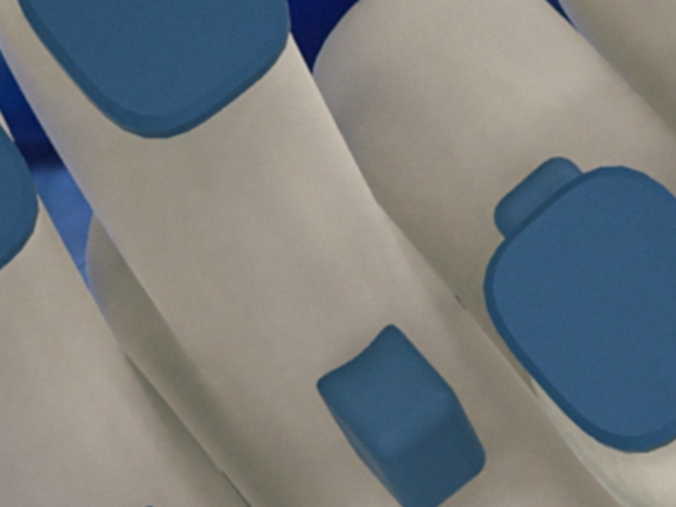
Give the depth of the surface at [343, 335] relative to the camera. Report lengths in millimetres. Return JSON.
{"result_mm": 493}

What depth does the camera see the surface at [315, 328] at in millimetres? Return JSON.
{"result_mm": 490}

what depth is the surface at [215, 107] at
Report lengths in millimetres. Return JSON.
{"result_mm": 436}

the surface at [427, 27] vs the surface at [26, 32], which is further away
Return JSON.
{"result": "surface at [427, 27]"}

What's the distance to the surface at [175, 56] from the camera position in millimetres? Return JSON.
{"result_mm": 436}

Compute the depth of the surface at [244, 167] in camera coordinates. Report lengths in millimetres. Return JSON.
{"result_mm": 459}

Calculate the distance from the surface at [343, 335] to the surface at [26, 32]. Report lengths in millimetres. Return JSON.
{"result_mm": 66}

